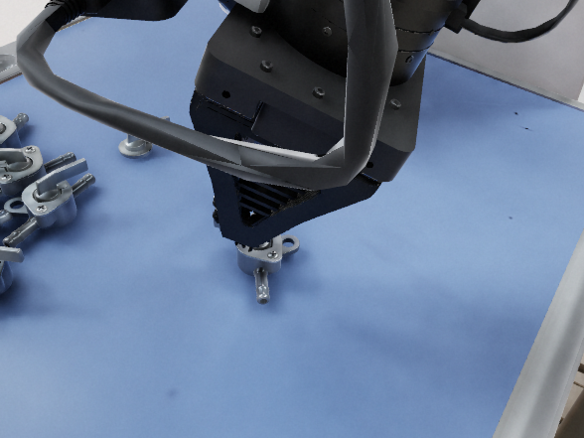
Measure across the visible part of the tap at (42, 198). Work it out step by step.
True span ≈ 2.6 cm
Opposite edges: (33, 181), (58, 228)
Apparent span = sqrt((58 - 33)^2 + (228 - 181)^2) = 53 px
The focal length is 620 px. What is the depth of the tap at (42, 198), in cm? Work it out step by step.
Depth = focal length * true span / apparent span = 620 * 2.6 / 53 = 30.4 cm
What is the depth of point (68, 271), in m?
0.283
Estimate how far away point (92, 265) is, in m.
0.288
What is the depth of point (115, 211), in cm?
31.5
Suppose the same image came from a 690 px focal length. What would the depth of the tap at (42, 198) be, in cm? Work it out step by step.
Depth = focal length * true span / apparent span = 690 * 2.6 / 53 = 33.8 cm
